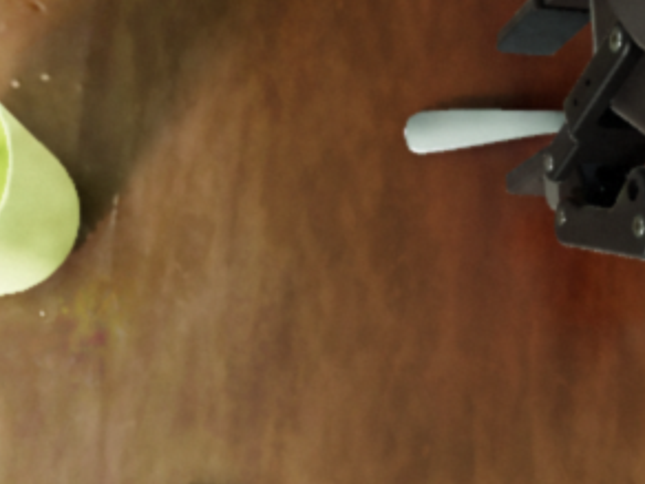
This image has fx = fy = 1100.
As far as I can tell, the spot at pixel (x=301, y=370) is 409 mm from the camera.
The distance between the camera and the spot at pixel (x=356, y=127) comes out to 423 mm.
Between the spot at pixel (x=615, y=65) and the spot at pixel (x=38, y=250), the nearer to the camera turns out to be the spot at pixel (x=615, y=65).
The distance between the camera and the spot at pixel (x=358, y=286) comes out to 411 mm.
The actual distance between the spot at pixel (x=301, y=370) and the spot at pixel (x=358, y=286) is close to 38 mm.
